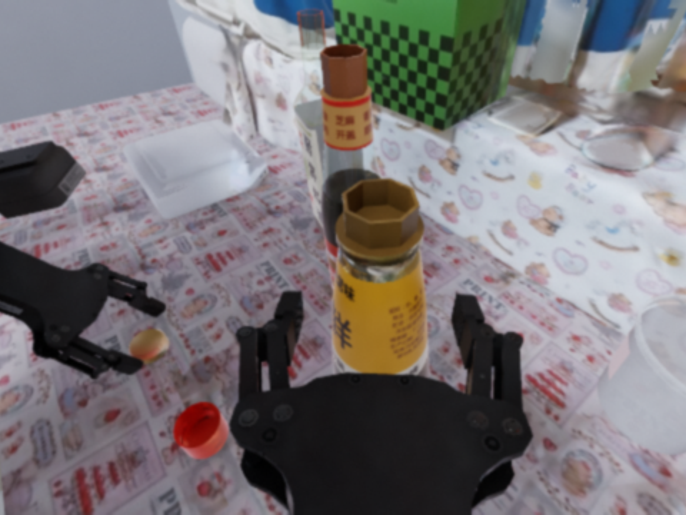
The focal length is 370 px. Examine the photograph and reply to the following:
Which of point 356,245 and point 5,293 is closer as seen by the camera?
point 356,245

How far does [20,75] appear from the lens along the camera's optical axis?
1.484 meters

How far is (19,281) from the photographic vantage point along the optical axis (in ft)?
1.036

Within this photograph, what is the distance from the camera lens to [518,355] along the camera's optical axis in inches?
5.27

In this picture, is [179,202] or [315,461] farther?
[179,202]

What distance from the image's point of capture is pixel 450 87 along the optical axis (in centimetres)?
37.3

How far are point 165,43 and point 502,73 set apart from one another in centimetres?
173.7

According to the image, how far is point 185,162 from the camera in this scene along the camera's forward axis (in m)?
0.585

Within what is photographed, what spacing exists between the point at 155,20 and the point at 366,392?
1.983 m

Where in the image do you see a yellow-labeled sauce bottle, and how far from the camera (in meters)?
(385, 325), 0.153 meters

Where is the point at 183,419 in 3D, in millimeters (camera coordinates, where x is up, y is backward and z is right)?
(-136, -319, -132)

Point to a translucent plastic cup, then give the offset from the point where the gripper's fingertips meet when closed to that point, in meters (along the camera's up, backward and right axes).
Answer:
[666, 384], offset (-0.069, -0.068, 0.213)

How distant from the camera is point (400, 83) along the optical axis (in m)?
0.416

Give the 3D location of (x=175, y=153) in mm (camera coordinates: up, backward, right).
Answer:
(163, -603, -262)

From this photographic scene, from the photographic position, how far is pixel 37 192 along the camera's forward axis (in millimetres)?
241

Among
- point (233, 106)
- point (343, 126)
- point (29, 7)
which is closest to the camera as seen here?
point (343, 126)

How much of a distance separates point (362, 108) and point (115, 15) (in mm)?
1788

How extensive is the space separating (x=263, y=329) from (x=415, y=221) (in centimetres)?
7.4

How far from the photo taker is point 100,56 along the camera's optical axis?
5.192ft
